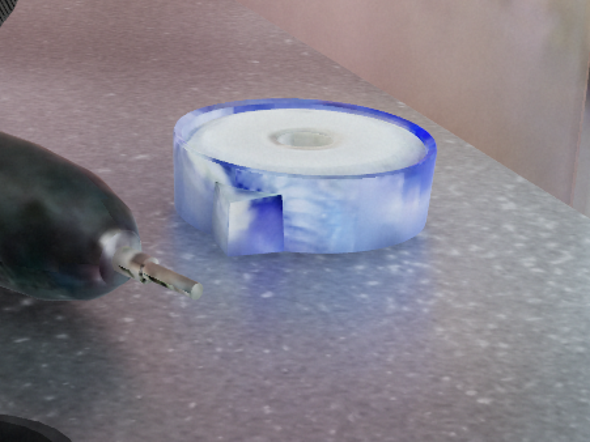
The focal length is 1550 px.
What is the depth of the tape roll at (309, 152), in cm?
53.1
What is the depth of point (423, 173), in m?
0.53
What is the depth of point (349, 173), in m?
0.51
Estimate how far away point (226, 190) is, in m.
0.51
